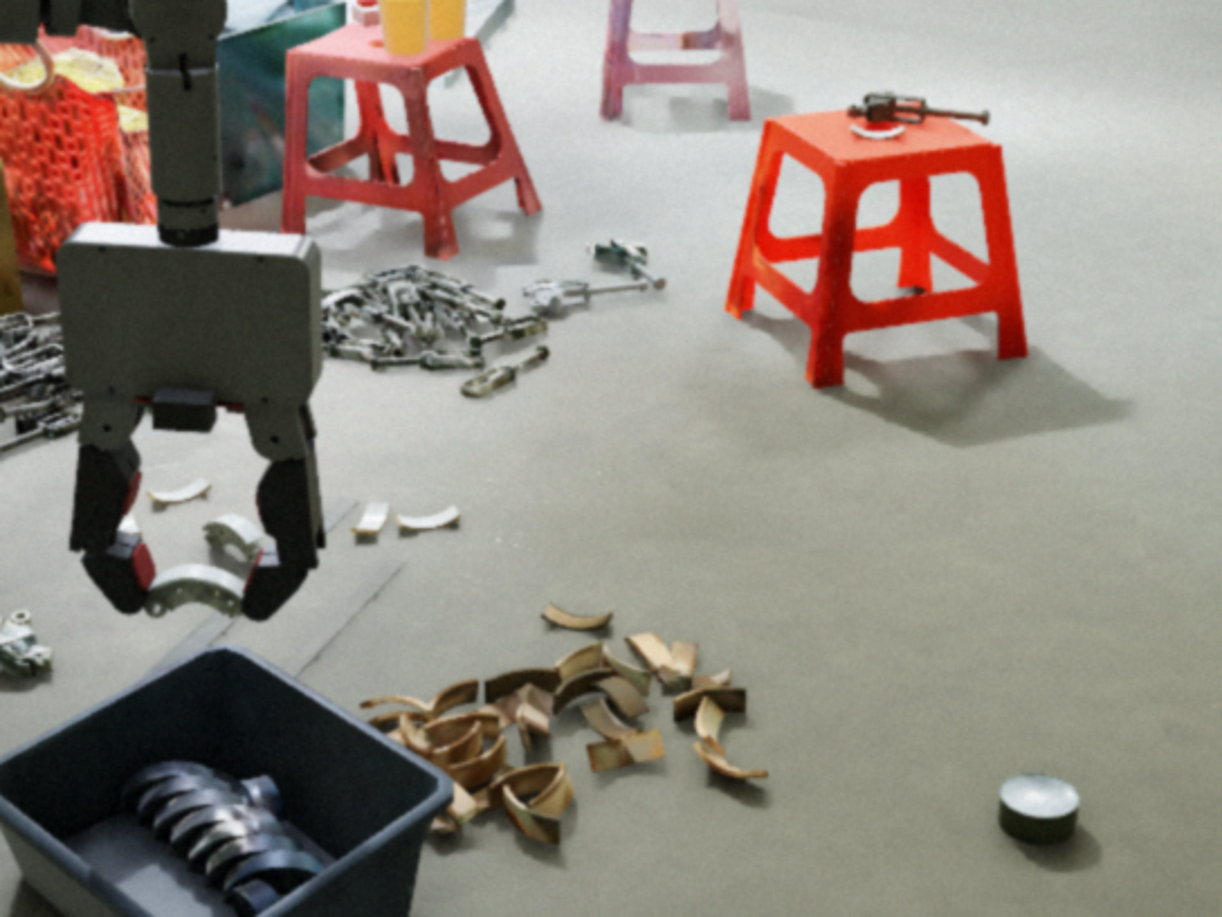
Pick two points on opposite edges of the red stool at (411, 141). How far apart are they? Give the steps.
Physical size ≈ 31.9 cm
Edges: (285, 137), (516, 145)
Apparent size = √((516 − 285)² + (145 − 137)²) = 231 px
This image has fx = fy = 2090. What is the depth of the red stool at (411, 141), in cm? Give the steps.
Depth = focal length × physical size / apparent size = 2090 × 31.9 / 231 = 288.6 cm
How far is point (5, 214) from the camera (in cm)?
258.8
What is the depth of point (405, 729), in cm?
168.9
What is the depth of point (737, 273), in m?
2.59
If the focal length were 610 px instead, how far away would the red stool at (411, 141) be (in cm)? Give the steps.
Depth = focal length × physical size / apparent size = 610 × 31.9 / 231 = 84.2 cm
